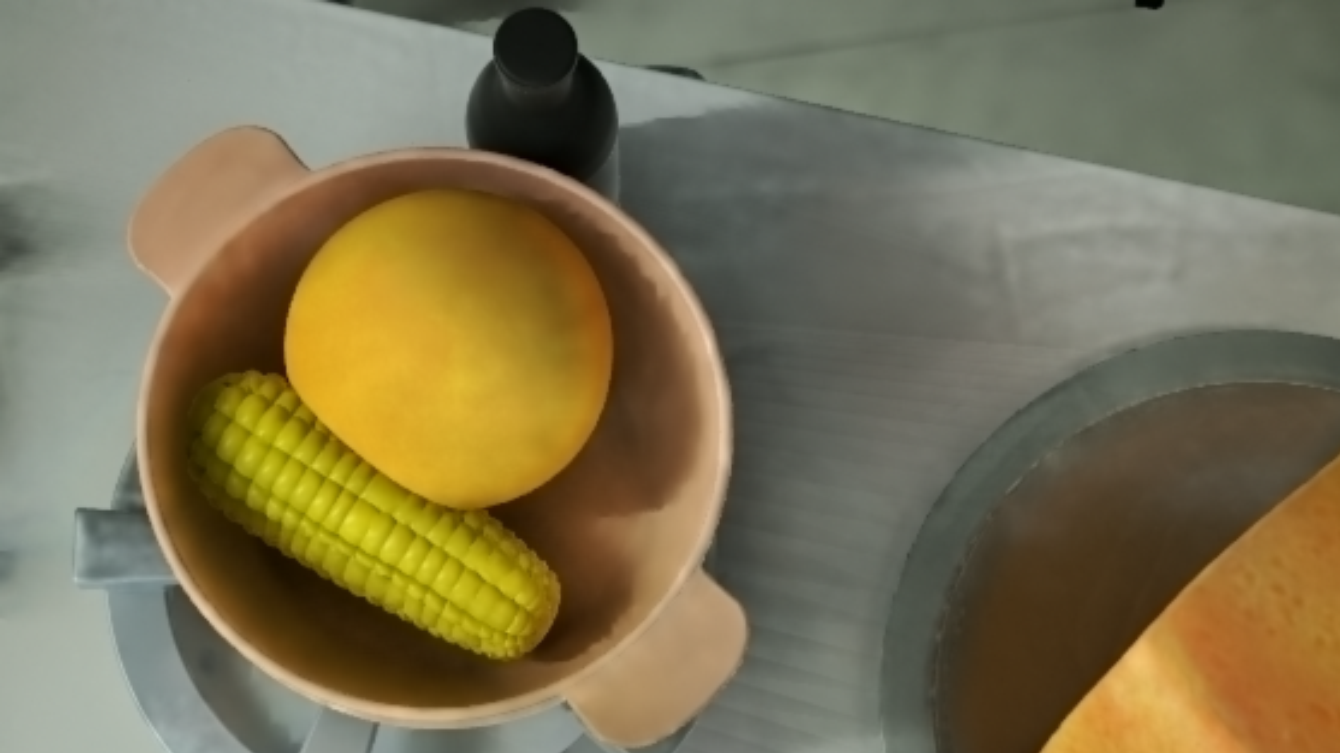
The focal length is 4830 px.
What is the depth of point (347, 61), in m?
1.07
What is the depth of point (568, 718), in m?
1.04
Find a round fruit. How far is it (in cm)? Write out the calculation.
Pixel: (439, 306)
Edge pixels: (341, 226), (572, 456)
Size in pixels = sqrt((572 - 341)^2 + (456 - 226)^2) = 326 px
True size ≈ 6.6 cm
Distance = focal length * true size / size in pixels = 4830 * 6.6 / 326 = 97.8 cm
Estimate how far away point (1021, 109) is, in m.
2.00
